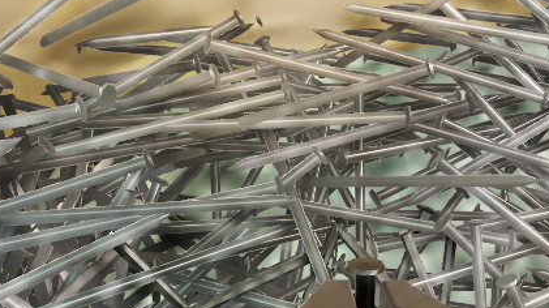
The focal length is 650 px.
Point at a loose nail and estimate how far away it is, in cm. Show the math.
Position in the image: (262, 158)
Edges: (224, 170), (404, 121)
Apparent span = sqrt((404 - 224)**2 + (170 - 121)**2) = 187 px
True span ~ 5.3 cm
Depth = focal length * true span / apparent span = 650 * 5.3 / 187 = 18.4 cm
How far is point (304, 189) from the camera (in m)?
0.20
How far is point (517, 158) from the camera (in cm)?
19.0
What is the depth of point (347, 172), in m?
0.20
